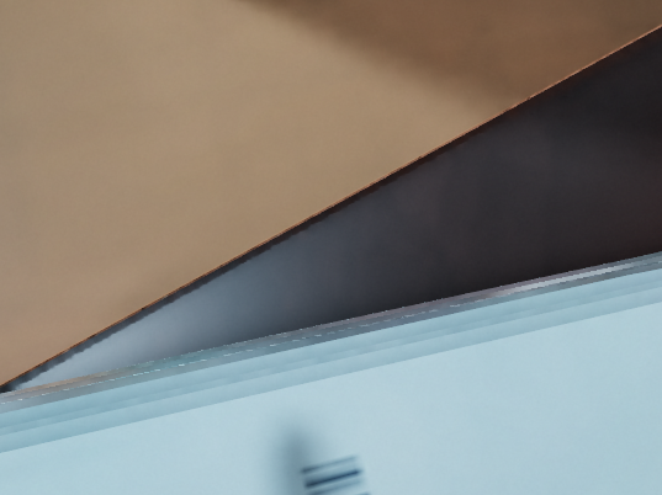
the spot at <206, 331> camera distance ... 22 centimeters
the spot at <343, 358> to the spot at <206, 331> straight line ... 4 centimeters
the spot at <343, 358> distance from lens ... 21 centimeters
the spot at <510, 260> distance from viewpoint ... 23 centimeters
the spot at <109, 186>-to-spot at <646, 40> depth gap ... 3 centimeters
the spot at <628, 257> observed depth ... 24 centimeters
